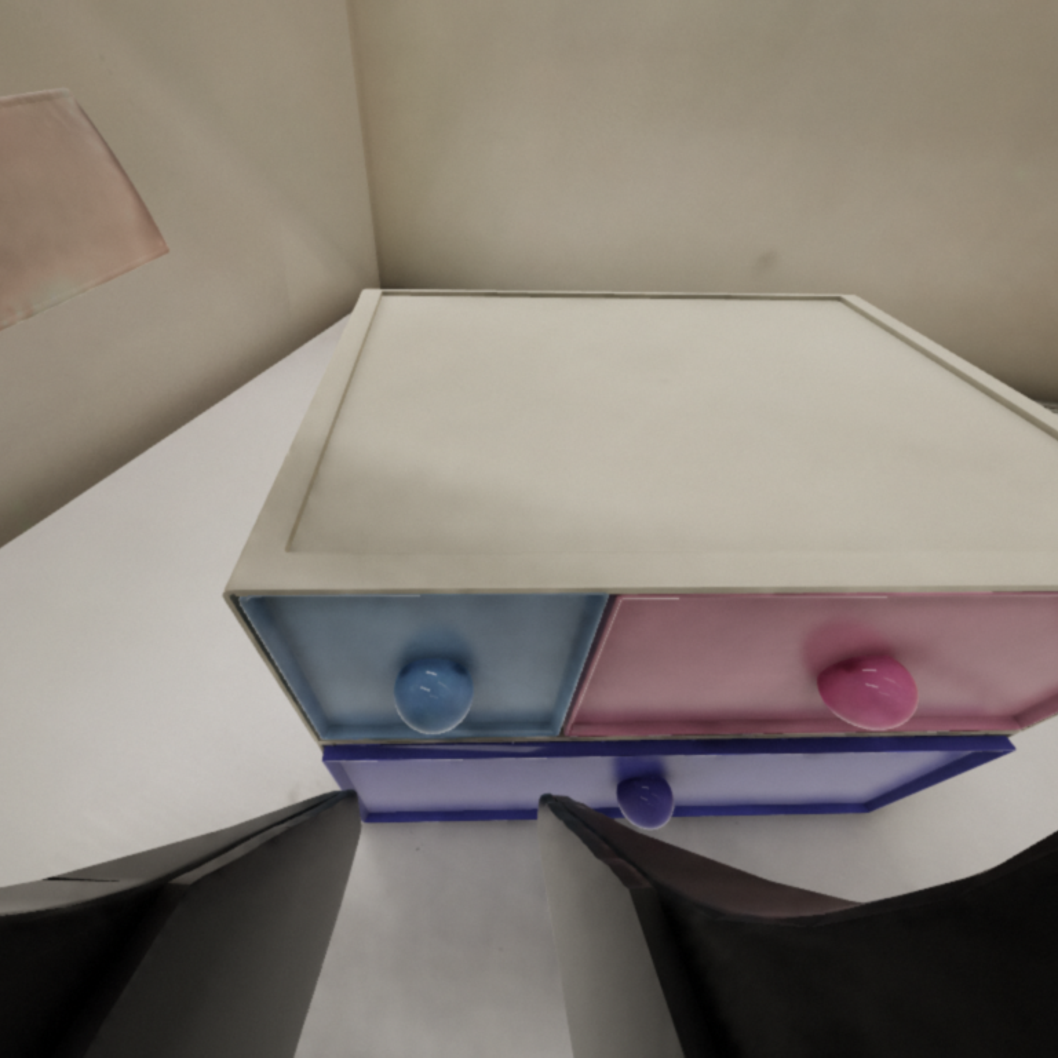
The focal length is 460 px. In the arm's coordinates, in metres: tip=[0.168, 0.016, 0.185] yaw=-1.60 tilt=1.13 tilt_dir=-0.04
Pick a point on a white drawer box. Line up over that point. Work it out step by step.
White drawer box: at (769, 488)
Where the gripper would land: (457, 877)
Offset right in the picture ≈ 0.079 m
Offset up in the picture ≈ 0.058 m
Picture right, in the arm's axes = (cos(yaw), sin(yaw)) = (cos(-1.60), sin(-1.60)) = (-0.029, -1.000)
Picture up, in the arm's axes = (-sin(yaw), cos(yaw)) = (1.000, -0.029)
Move = offset right * picture right + offset up * picture up = 0.079 * (-0.029, -1.000) + 0.058 * (1.000, -0.029) = (0.056, -0.081) m
Goal = tip + move = (0.168, 0.016) + (0.056, -0.081) = (0.224, -0.065) m
Distance to move = sqrt(0.056^2 + (-0.081)^2) = 0.098 m
Lined up before moving (within 0.02 m)? 0.098 >= 0.02, so no
